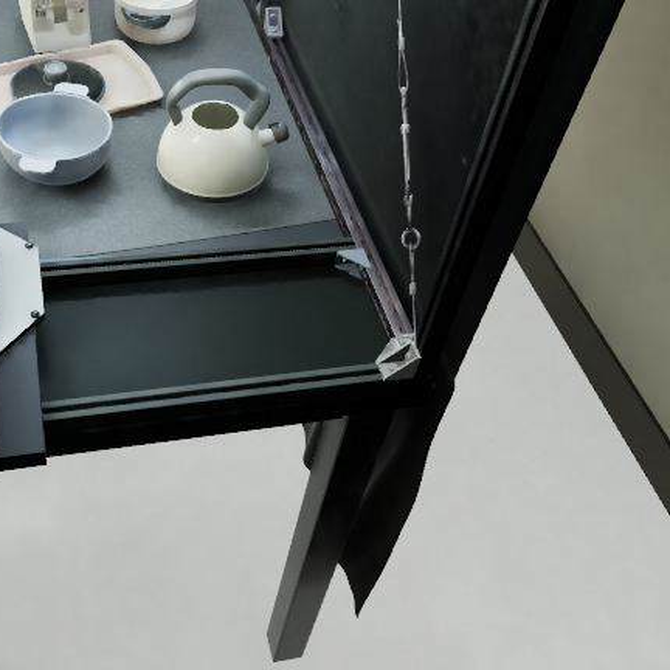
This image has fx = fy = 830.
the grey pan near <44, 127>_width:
12.5 cm
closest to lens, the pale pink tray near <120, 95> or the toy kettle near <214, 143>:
the toy kettle
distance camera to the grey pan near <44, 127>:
94.8 cm
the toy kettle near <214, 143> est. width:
11.2 cm
